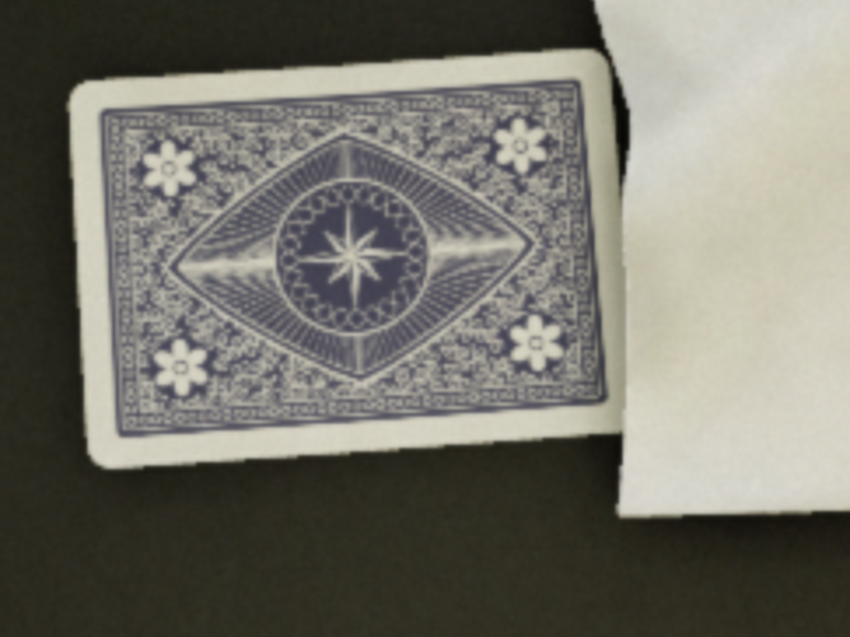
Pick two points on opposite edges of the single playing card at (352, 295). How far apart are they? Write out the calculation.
Actual span ≈ 6.3 cm
Edge pixels: (338, 66), (363, 451)
Span in pixels = √((363 − 338)² + (451 − 66)²) = 386 px
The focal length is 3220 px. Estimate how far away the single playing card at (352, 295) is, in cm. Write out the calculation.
Depth = focal length × actual span ÷ span in pixels = 3220 × 6.3 ÷ 386 = 52.6 cm
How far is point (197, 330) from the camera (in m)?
0.516
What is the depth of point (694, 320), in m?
0.509
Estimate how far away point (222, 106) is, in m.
0.523
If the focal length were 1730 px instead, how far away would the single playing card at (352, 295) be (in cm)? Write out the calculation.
Depth = focal length × actual span ÷ span in pixels = 1730 × 6.3 ÷ 386 = 28.2 cm
